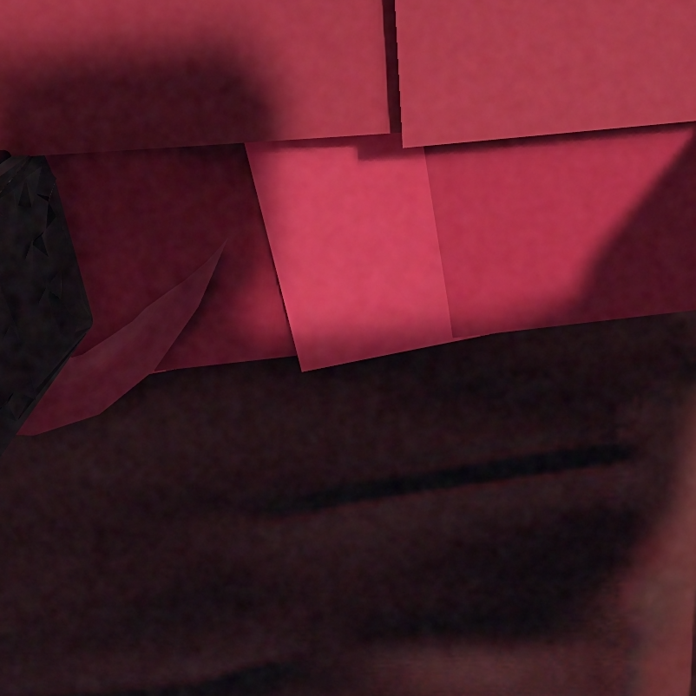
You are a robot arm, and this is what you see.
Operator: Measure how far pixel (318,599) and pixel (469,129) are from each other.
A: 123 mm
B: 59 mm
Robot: A
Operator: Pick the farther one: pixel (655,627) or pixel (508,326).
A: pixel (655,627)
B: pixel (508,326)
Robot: A
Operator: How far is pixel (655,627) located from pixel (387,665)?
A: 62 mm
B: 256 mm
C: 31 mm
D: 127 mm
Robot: A
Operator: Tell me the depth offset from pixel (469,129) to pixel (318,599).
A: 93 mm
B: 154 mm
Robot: A
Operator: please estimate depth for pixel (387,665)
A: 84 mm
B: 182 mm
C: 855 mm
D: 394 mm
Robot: B
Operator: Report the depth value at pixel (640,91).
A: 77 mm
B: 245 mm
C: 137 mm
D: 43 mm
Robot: A
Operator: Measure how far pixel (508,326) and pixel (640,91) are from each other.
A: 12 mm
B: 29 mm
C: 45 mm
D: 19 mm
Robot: C
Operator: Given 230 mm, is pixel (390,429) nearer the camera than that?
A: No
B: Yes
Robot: B
